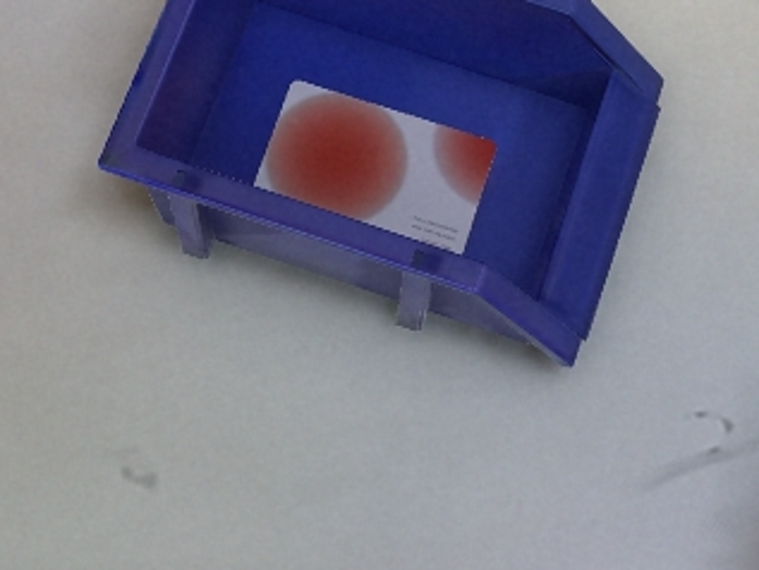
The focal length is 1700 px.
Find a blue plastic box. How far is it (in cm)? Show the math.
Location: (563, 188)
Endpoints: (148, 42), (630, 203)
Span in the image = √((630 - 148)² + (203 - 42)²) = 508 px
Actual span ≈ 18.8 cm
Distance from the camera = focal length × actual span / span in the image = 1700 × 18.8 / 508 = 62.9 cm
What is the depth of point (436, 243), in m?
0.657
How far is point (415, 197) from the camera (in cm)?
66.2
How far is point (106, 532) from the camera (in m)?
0.623
